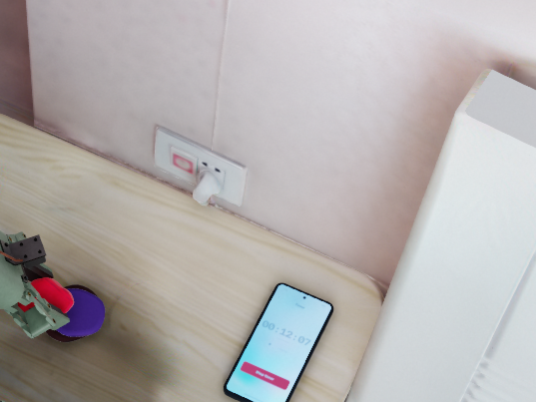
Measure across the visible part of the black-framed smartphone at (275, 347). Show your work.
Physical size ≈ 7.5 cm
Endpoints: (250, 335), (308, 364)
Size in the image = √((308 - 250)² + (364 - 335)²) = 65 px
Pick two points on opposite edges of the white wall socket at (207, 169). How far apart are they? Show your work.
Physical size ≈ 12.3 cm
Endpoints: (154, 145), (245, 187)
Size in the image = √((245 - 154)² + (187 - 145)²) = 100 px
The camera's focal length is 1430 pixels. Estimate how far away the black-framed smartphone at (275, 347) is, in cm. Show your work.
Distance = focal length × physical size / size in the image = 1430 × 7.5 / 65 = 165.0 cm
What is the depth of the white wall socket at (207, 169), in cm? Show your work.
Distance = focal length × physical size / size in the image = 1430 × 12.3 / 100 = 175.9 cm
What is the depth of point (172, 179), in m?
1.778
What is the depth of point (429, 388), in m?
1.567
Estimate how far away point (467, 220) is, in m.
1.374
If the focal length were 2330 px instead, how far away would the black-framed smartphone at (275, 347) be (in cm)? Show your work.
Distance = focal length × physical size / size in the image = 2330 × 7.5 / 65 = 268.8 cm
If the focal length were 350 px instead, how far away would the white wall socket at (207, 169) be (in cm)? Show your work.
Distance = focal length × physical size / size in the image = 350 × 12.3 / 100 = 43.0 cm
